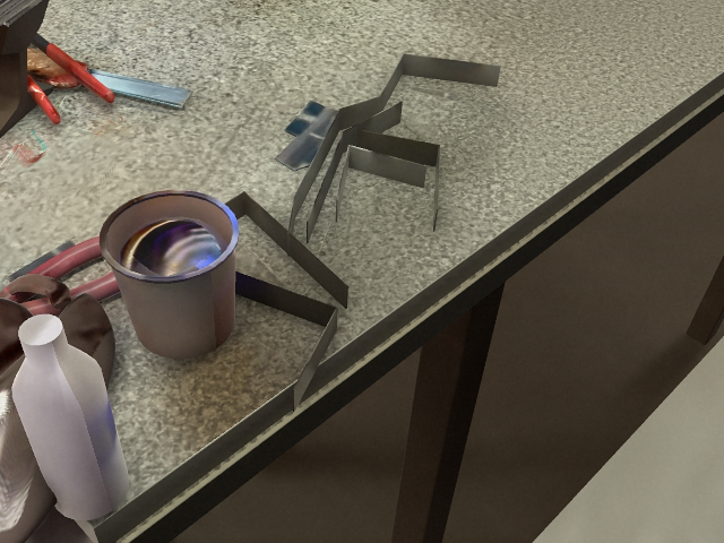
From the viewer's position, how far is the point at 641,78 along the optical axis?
86.1 centimetres

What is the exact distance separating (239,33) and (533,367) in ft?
3.777

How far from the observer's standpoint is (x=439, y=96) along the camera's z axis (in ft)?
2.680

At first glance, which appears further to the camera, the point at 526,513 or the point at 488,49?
the point at 526,513

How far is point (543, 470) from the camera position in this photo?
1630 mm

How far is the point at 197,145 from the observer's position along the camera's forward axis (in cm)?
74.0

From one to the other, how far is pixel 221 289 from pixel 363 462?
1.146m

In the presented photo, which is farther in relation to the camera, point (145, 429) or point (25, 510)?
point (145, 429)

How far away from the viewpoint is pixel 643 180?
2315 millimetres

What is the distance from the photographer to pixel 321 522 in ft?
5.008

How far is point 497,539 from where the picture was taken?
4.989 ft

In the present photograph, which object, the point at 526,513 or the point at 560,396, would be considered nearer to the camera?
the point at 526,513

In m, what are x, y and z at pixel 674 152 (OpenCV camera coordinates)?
(0.902, -0.344, 2.419)

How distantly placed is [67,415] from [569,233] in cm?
186.1

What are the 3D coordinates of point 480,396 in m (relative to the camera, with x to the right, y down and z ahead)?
(0.247, 0.261, 1.750)

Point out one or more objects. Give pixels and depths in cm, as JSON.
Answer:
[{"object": "bent metal strip", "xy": [412, 68], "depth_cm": 83.5}, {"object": "brown cup", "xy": [207, 313], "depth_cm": 54.2}, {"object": "white bottle", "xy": [67, 414], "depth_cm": 41.0}]

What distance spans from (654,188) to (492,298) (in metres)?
1.692

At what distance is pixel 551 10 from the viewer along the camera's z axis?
3.143 ft
